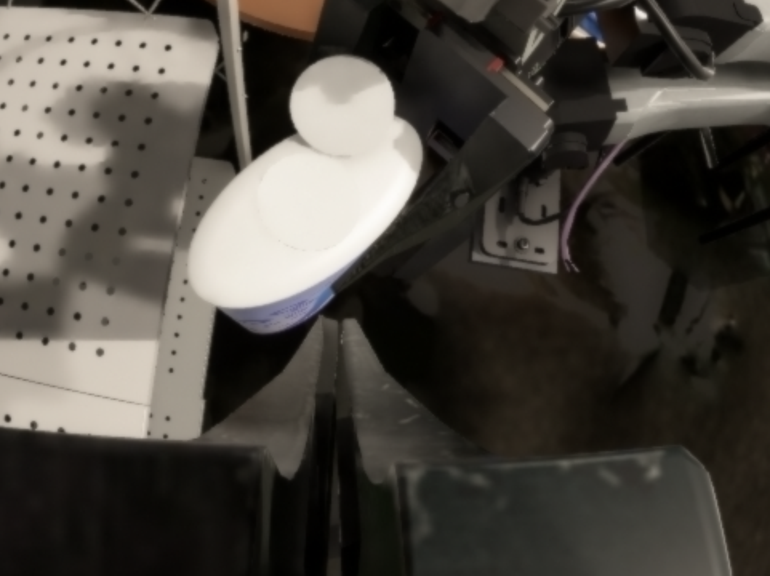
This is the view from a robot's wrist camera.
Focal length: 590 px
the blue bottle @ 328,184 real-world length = 10.7 cm
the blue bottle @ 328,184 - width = 5.5 cm
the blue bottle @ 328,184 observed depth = 22.1 cm
